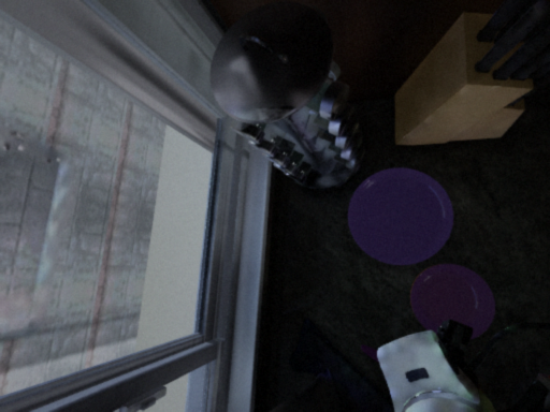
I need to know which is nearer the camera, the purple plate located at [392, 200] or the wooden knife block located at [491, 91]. the wooden knife block
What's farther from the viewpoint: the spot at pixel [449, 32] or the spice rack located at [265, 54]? the spot at pixel [449, 32]
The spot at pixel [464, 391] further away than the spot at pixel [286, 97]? no
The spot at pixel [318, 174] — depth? approx. 67.1 centimetres
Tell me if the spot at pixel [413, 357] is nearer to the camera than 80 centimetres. yes
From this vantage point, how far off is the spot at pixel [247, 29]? approx. 40.8 centimetres
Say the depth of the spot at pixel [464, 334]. approx. 39.4 centimetres
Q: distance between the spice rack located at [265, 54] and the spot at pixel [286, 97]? approx. 6.4 centimetres
